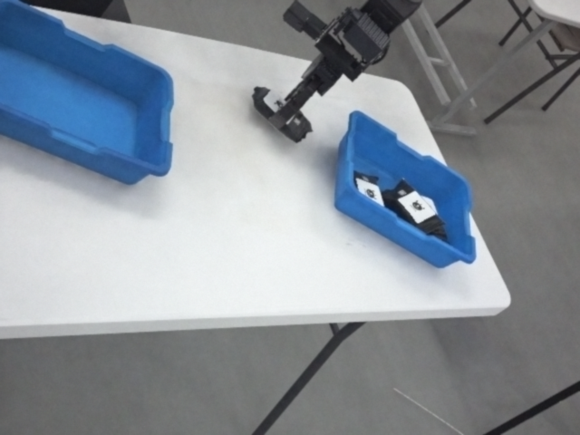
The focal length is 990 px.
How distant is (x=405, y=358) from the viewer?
116.64 inches

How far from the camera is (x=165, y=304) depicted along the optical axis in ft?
4.850

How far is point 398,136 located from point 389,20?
0.473 metres

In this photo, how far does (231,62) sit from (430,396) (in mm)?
1413

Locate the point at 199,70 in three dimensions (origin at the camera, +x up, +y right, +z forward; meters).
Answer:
(0.276, -0.169, 1.852)

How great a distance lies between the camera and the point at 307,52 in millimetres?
3590

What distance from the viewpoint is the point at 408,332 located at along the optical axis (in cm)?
304.0

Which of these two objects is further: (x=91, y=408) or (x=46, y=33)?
(x=91, y=408)

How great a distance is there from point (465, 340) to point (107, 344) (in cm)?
132.4

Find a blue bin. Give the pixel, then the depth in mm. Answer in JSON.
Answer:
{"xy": [449, 195], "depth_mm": 2070}

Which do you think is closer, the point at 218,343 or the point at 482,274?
the point at 482,274

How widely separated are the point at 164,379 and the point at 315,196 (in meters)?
0.762

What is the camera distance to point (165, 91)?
1.639m

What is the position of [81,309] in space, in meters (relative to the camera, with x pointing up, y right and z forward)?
(-0.129, -0.292, 1.379)

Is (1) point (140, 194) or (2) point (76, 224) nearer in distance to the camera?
(2) point (76, 224)

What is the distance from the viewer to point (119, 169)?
152.5cm

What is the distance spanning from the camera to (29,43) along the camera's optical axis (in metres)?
1.575

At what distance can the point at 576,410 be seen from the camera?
335.7cm

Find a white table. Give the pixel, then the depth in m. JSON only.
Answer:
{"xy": [546, 9], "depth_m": 3.162}
